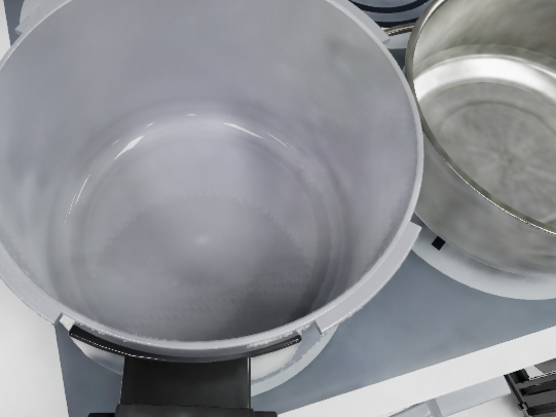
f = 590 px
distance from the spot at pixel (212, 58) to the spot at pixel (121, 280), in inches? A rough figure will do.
around 4 in

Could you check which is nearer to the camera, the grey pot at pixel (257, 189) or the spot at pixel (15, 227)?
the spot at pixel (15, 227)

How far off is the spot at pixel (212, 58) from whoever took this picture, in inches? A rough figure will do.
around 9 in

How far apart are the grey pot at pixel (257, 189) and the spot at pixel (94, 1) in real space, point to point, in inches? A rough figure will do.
around 4 in

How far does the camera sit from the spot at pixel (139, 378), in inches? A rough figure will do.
around 5 in

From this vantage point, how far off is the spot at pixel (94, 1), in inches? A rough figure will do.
around 7 in

